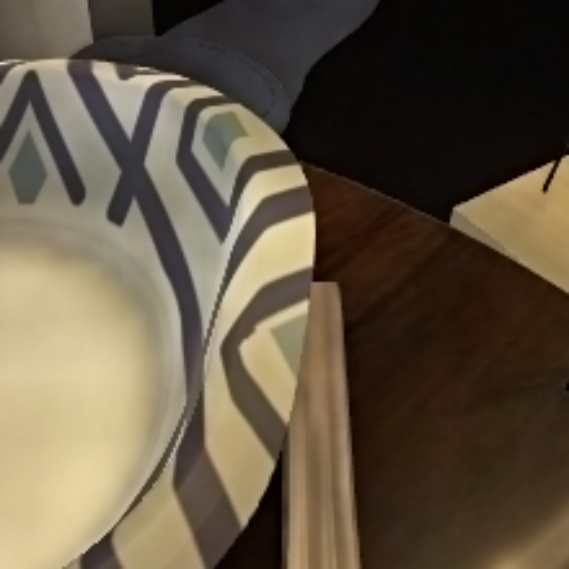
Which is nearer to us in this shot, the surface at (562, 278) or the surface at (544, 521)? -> surface at (544, 521)
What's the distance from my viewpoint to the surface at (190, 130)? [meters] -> 0.119
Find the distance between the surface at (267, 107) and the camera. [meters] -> 1.369
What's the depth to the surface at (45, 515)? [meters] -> 0.099
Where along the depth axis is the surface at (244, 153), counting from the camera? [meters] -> 0.107
